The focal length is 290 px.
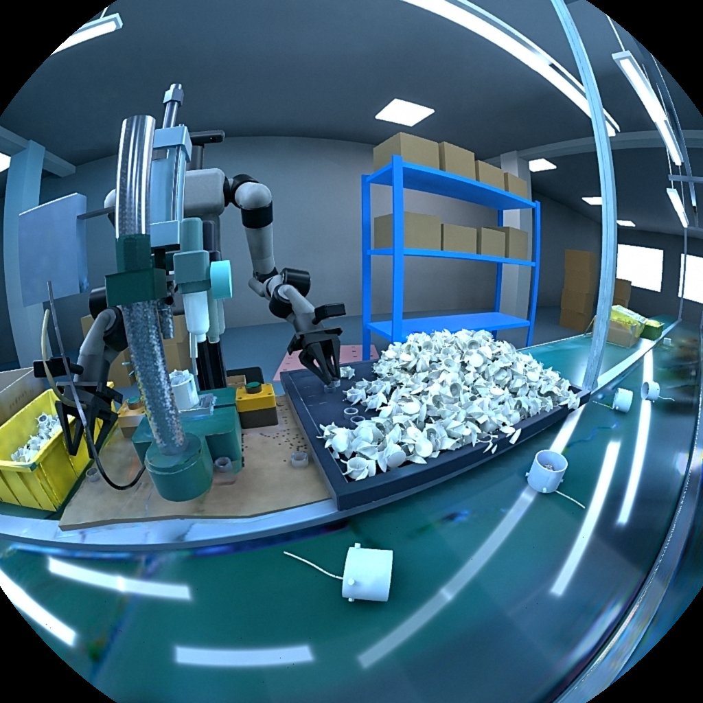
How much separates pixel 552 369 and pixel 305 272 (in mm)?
730

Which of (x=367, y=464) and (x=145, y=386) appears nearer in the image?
(x=145, y=386)

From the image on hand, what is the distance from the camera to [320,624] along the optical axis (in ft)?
0.58

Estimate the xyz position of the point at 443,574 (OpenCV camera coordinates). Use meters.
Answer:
(0.092, 0.224, 0.222)

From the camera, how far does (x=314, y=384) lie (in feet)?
2.05

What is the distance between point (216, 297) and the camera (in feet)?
0.85

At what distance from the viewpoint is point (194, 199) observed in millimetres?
624

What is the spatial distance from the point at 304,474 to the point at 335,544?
0.369ft

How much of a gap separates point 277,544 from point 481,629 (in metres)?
0.23

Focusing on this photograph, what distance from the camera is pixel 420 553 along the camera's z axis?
25.2cm

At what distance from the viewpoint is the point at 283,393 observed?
2.26 m

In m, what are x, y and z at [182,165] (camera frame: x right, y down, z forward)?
(-0.248, -0.273, 0.317)

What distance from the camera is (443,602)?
191 mm

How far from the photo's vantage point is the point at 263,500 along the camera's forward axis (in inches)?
12.15

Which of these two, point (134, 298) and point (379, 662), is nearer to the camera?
point (379, 662)

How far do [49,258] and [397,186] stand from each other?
211.9cm

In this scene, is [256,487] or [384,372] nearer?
[256,487]
